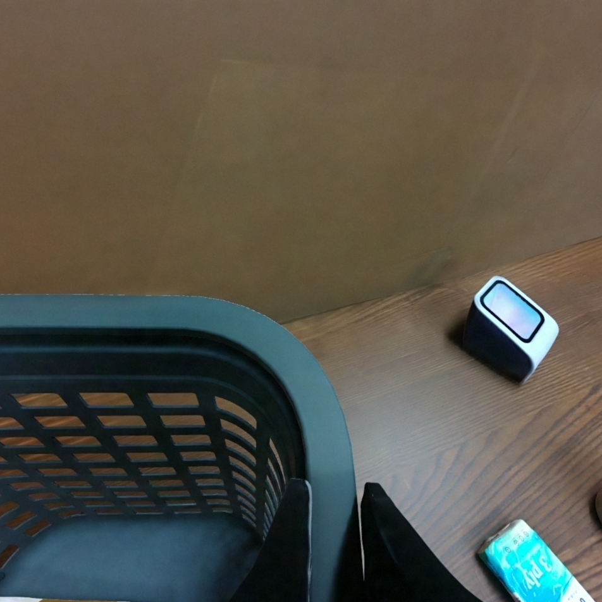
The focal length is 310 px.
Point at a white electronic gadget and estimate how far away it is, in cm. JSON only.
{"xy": [528, 329], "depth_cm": 42.4}
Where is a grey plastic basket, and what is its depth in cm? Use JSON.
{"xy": [59, 336], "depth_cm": 14.5}
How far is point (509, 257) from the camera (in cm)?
60.2
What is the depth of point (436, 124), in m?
0.34
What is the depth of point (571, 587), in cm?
26.7
